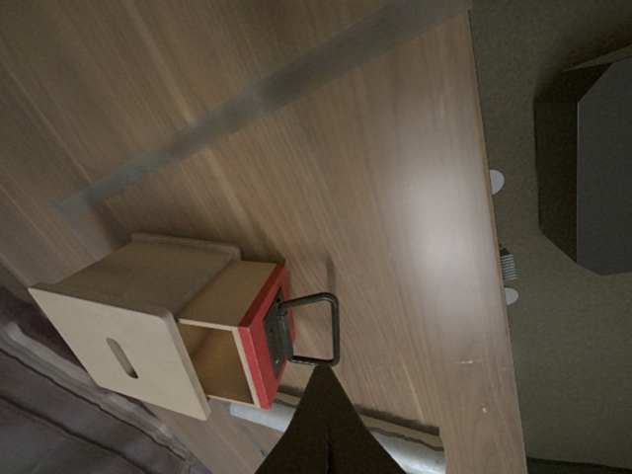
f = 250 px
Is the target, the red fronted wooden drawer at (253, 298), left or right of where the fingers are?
left
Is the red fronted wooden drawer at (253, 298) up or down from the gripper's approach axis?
down
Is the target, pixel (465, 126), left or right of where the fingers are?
right
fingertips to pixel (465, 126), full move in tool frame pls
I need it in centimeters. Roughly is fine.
right by 10, up by 10 and forward by 12
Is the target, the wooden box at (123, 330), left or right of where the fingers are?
left
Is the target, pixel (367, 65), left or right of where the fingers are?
right
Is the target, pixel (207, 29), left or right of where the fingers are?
left
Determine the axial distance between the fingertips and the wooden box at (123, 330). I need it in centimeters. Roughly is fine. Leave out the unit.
12
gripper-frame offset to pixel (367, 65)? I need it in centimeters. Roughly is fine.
right by 3, up by 14 and forward by 13
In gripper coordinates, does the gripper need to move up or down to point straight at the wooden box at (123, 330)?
down
